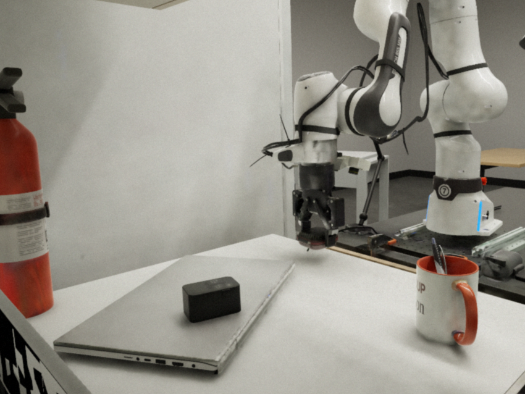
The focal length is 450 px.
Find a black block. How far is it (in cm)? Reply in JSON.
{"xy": [198, 298], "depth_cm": 61.8}
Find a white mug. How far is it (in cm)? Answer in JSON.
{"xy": [438, 320], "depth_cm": 59.6}
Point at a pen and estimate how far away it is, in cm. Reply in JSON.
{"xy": [439, 268], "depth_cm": 64.1}
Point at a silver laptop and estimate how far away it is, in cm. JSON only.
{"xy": [162, 324], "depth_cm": 61.8}
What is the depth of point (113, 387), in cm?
51.3
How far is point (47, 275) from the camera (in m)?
0.713
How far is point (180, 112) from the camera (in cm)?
100.4
